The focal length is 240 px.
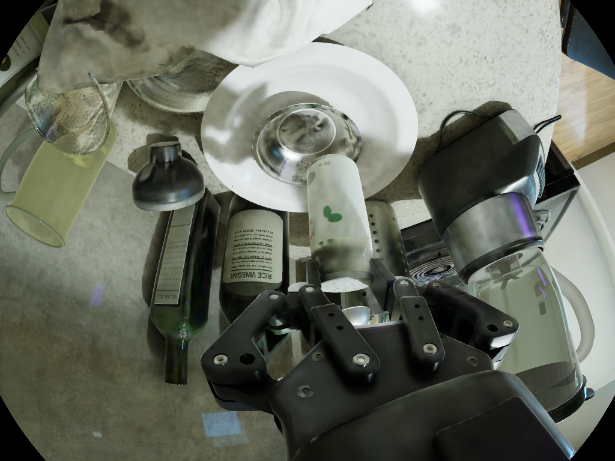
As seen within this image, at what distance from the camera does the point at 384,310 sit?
137 mm

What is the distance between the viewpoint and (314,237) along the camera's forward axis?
16.7 centimetres

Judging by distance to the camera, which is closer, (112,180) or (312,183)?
(312,183)

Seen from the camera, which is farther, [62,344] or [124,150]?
[124,150]

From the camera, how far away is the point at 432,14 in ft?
0.436

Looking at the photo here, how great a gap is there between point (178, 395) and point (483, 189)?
1.514 ft

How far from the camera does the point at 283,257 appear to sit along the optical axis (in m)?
0.310

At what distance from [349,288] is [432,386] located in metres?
0.133

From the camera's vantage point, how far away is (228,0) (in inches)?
2.98

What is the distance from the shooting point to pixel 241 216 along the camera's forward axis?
0.316 meters

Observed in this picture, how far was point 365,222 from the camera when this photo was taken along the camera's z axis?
6.58 inches

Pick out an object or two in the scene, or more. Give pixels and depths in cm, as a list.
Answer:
- glass jug [65,176]: 14.2 cm
- black dome [154,179]: 21.7 cm
- small steel bowl [267,141]: 25.6 cm
- spice jar [330,204]: 16.7 cm
- tall green oil bottle [187,278]: 26.0 cm

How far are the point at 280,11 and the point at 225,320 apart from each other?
1.292 ft

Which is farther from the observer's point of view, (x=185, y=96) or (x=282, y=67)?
(x=185, y=96)

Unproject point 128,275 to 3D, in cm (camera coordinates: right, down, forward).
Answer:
(-23.4, 5.8, 24.9)

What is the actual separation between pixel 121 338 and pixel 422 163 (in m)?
0.466

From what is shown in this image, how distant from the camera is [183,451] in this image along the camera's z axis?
19.7 cm

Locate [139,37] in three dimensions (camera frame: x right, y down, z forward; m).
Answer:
(-0.112, -0.129, 0.095)
